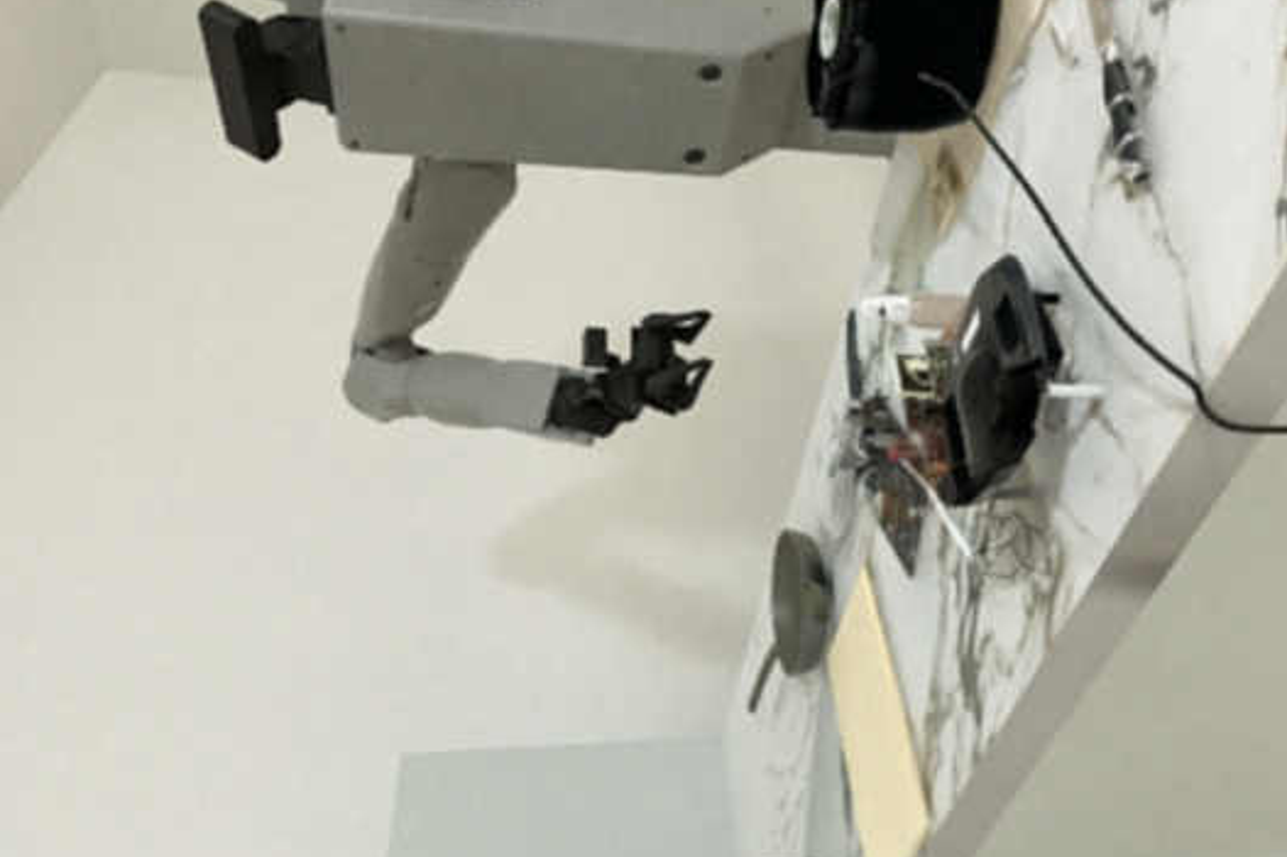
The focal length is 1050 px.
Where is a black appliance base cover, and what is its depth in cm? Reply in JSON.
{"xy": [999, 326], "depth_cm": 81.6}
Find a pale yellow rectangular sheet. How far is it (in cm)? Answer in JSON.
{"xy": [879, 799], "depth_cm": 117.4}
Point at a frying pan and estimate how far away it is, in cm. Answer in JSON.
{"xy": [811, 596], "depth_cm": 138.9}
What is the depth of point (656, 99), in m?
1.147
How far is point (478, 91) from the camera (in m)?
1.109
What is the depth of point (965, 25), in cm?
91.3
